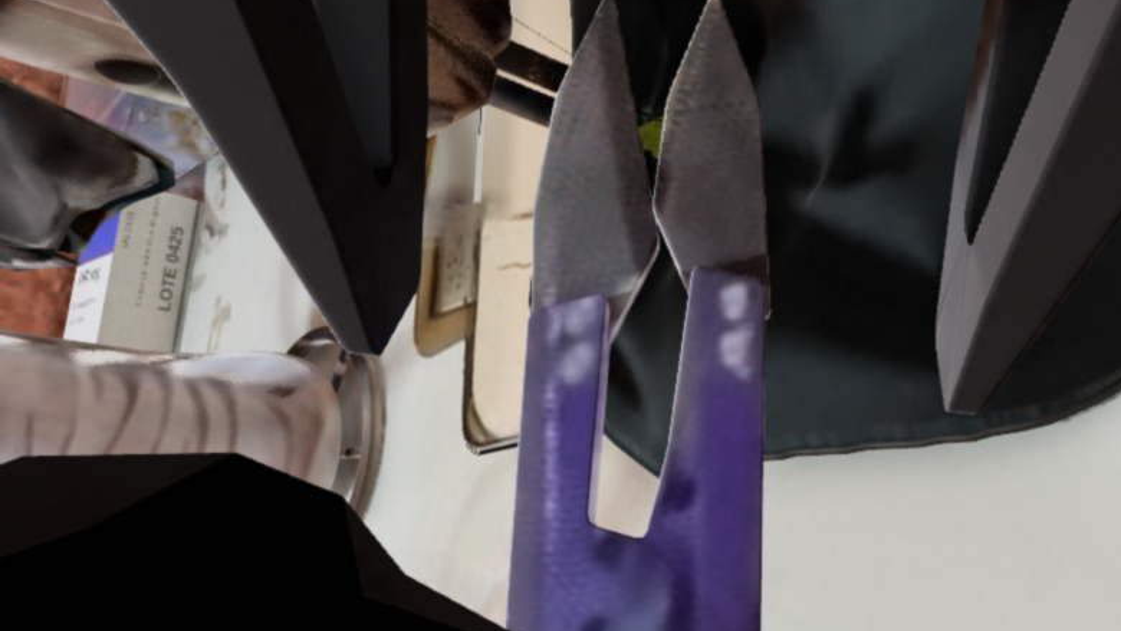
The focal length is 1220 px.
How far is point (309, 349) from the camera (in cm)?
41.7
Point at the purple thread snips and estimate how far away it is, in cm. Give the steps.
Pixel: (589, 232)
Edge pixels: (523, 386), (764, 377)
Size in pixels = √((764 − 523)² + (386 − 377)²) = 241 px
Actual size ≈ 2.5 cm
Distance = focal length × actual size ÷ size in pixels = 1220 × 2.5 ÷ 241 = 12.7 cm
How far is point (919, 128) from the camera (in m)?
0.235
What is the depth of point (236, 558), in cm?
1.9
